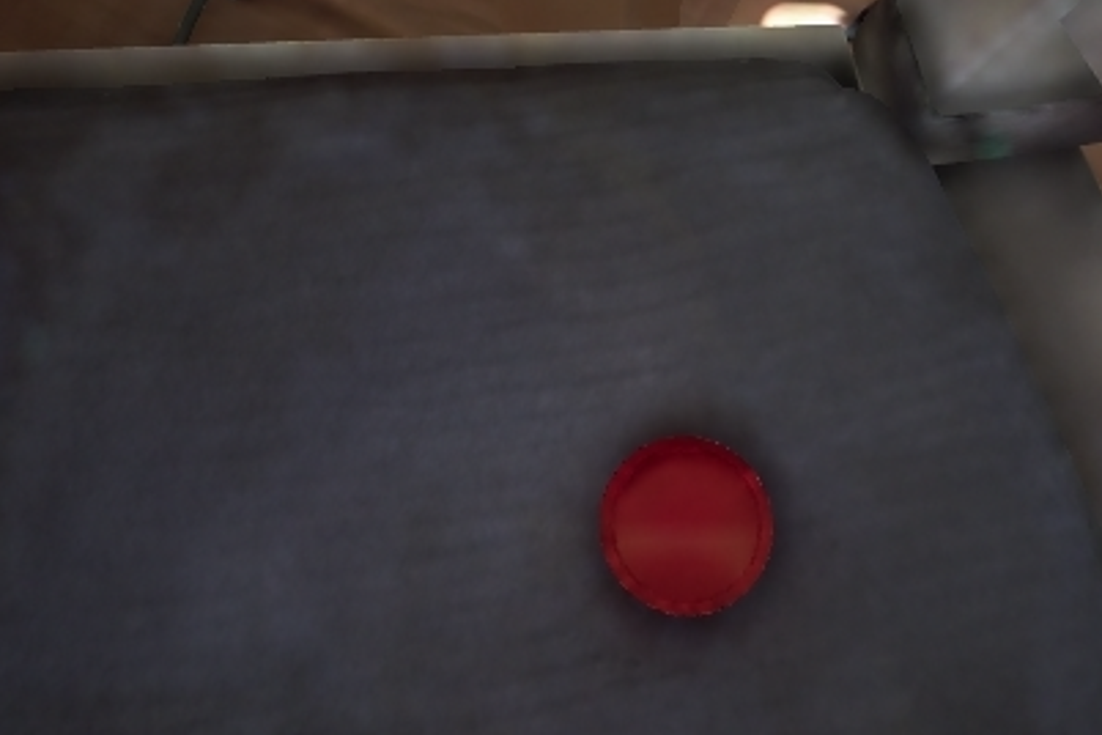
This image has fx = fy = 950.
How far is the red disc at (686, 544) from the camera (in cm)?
17.6
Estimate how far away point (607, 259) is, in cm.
20.0
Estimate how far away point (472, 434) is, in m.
0.191
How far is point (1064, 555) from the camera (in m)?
0.179
